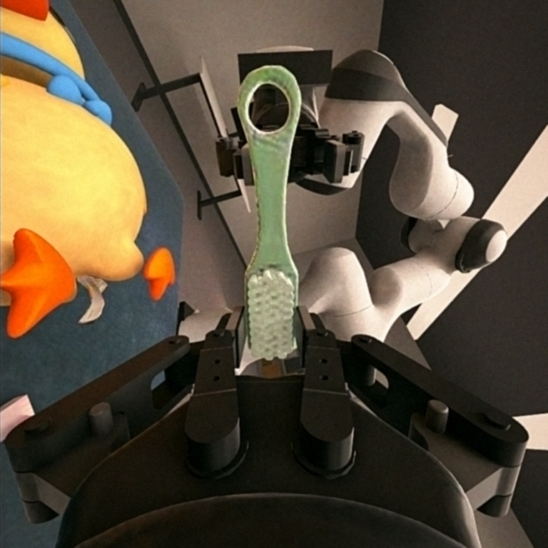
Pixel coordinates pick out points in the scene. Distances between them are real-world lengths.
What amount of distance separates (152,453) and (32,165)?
130 millimetres

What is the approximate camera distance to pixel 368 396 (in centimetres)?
9.9

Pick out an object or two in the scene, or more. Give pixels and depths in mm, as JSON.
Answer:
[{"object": "light green brush", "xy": [277, 273], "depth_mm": 138}]

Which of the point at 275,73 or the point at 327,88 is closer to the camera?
the point at 275,73

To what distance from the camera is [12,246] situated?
99 mm

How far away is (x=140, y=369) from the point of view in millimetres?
85

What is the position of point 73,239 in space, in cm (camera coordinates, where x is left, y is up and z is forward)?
(10.5, 1.8, 12.5)

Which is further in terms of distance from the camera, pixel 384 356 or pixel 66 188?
pixel 66 188

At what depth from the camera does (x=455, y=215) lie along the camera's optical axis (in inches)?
20.14

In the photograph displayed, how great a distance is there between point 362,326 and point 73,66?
1.577ft

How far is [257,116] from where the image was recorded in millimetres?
274

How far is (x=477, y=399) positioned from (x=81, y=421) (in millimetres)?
114

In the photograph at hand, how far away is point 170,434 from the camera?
0.06m

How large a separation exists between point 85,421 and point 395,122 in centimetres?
47.3

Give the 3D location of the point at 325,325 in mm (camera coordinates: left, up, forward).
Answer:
(-105, -104, 483)

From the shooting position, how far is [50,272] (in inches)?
3.78

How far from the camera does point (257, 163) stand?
0.12 m

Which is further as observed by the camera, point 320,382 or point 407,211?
point 407,211
